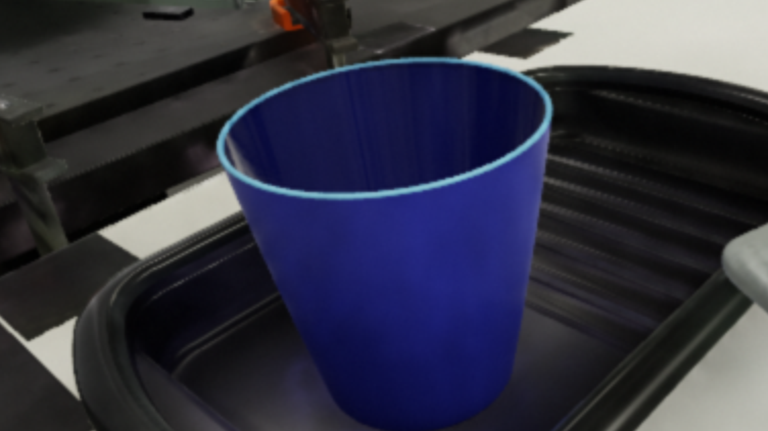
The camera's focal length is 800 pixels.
Estimate the physical length of the blue cup @ [421, 333] from the picture. I need it in centimetres. -> 9.6 cm.
Measured side to side, is the blue cup @ [421, 333] larger than 10 cm? True or false? -> False.
